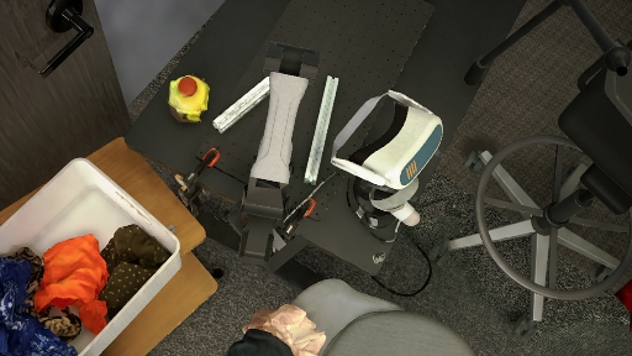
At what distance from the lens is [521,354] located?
2232mm

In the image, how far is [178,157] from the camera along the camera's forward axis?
1.486 meters

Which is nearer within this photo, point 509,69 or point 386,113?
point 386,113

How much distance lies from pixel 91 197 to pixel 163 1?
79.6 cm

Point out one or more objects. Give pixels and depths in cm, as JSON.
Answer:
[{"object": "silver aluminium profiles", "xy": [310, 172], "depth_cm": 147.4}, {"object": "leopard print cloth", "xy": [66, 331], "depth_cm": 139.4}, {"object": "clamp", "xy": [298, 219], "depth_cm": 142.7}, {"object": "orange cloth", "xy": [83, 272], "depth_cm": 142.7}, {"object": "white plastic bin", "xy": [73, 208], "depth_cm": 152.4}]

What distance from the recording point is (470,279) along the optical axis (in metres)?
2.293

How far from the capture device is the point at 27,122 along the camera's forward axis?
1.553m

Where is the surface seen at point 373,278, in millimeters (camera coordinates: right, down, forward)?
(184, 323, 2246)

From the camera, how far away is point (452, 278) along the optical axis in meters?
2.286

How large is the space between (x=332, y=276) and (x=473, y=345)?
1.630ft

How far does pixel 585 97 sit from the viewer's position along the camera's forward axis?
1773mm

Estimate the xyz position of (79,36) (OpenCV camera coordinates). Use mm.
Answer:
(-457, -273, 1352)

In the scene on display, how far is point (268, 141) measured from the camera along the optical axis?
1.169 m

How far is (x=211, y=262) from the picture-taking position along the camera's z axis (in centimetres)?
220.7

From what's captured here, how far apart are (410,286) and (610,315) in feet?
2.222

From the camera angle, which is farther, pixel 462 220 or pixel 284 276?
pixel 462 220

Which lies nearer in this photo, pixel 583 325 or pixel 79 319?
pixel 79 319

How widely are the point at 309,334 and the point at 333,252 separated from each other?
0.173 meters
